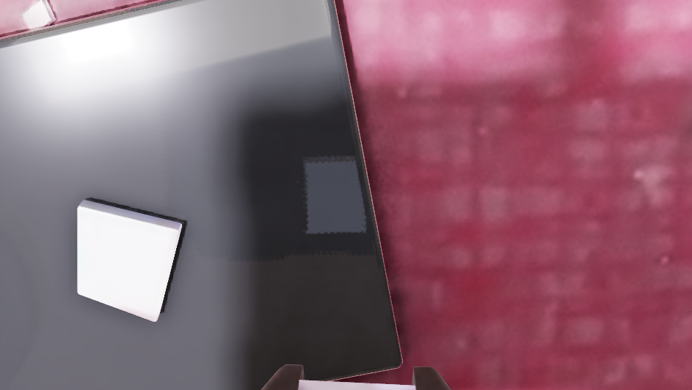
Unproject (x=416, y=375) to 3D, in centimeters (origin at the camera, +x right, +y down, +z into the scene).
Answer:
(0.9, 2.4, 10.8)

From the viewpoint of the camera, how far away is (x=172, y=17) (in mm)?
138

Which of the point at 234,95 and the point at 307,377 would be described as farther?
the point at 307,377

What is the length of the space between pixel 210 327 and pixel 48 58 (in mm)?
59

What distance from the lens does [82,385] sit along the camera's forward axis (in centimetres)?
16.2

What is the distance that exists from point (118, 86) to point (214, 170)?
2.2 cm

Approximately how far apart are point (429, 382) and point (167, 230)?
0.206ft

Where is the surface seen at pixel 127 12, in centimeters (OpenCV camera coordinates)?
(-3.8, -3.1, 13.8)

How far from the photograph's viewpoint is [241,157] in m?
0.147

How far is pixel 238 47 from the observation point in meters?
0.140

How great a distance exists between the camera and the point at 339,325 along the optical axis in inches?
6.29

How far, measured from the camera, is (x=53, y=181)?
14.7 cm

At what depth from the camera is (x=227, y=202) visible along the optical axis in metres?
0.150

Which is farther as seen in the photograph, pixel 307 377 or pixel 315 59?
pixel 307 377

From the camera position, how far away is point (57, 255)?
152 mm
